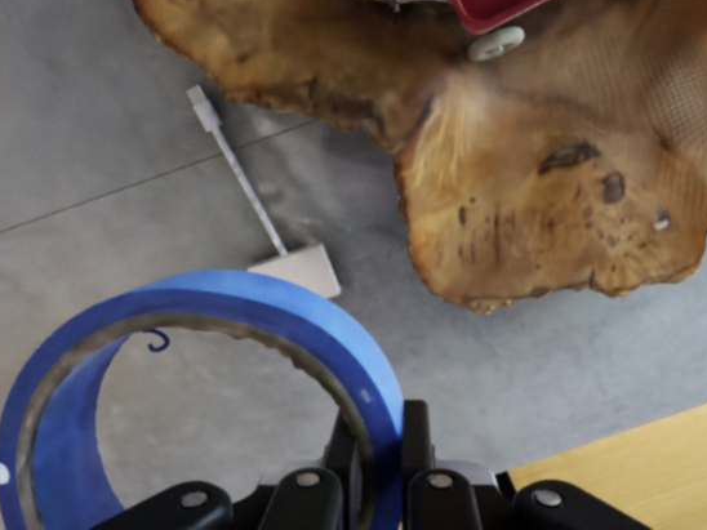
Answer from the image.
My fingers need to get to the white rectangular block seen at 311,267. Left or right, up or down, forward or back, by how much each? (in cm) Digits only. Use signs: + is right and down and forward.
(-3.8, -2.9, +11.2)
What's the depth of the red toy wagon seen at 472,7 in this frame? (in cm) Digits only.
18.6
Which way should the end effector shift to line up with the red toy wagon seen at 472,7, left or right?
right
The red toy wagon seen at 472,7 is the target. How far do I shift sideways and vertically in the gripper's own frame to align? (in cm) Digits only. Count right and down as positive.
(+3.0, -13.1)
